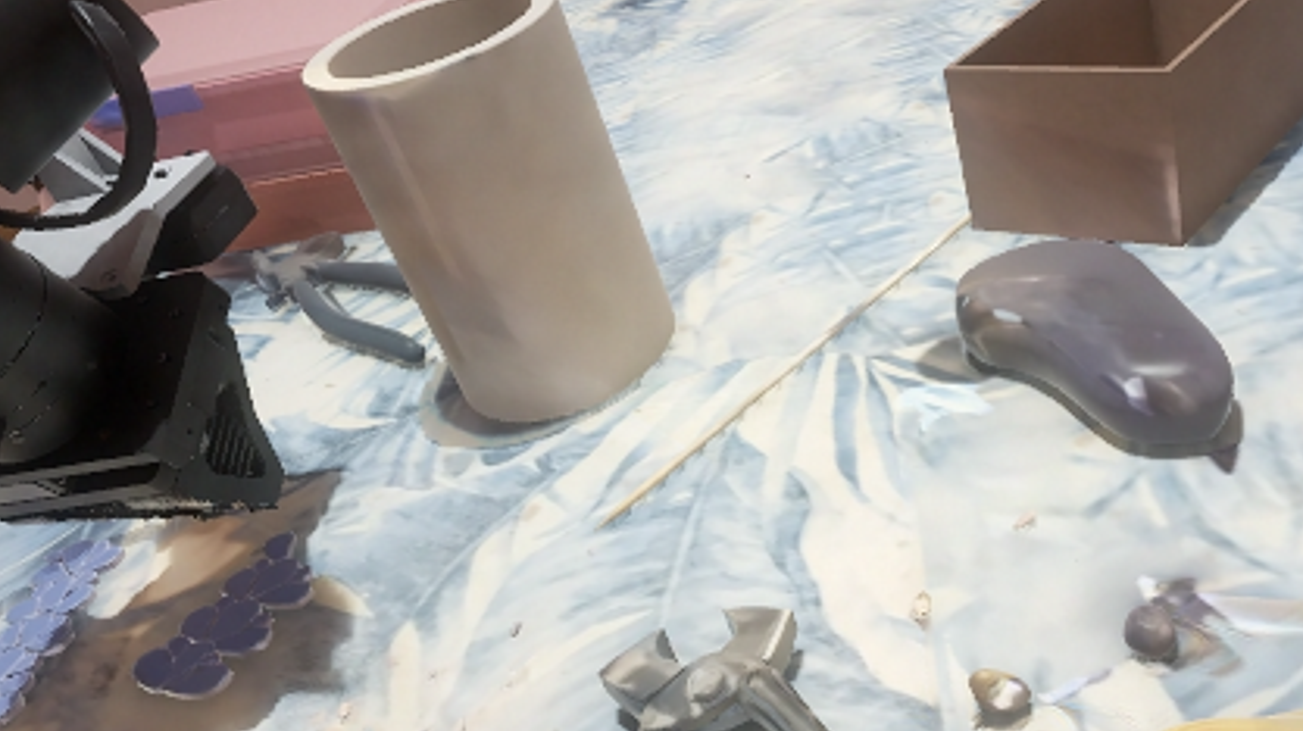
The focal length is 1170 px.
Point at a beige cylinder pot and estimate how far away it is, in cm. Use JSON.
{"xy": [476, 110], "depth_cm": 42.2}
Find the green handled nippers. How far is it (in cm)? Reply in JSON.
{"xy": [748, 666], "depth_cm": 34.2}
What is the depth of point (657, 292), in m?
0.51
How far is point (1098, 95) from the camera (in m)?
0.47
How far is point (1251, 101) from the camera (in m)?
0.51
